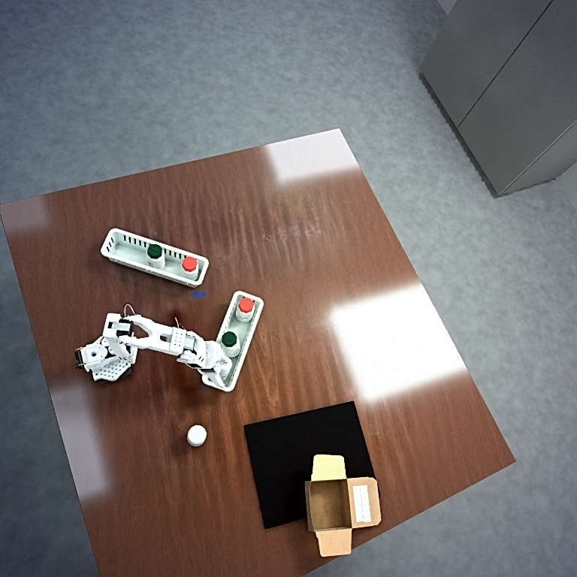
distance from the green capped pill bottle near (157, 257) to the black mat near (276, 439) - 0.55 metres
camera proximity the cardboard box near (324, 502) vs the surface at (225, 104) - The cardboard box near (324, 502)
the black mat near (276, 439) depth from viewpoint - 1.26 metres
distance from camera to the green capped pill bottle near (157, 257) - 1.31 metres
farther item, the surface at (387, 550) vs the surface at (462, 318) - The surface at (462, 318)
the surface at (186, 236) to the cardboard box near (324, 502) dist - 0.78 metres
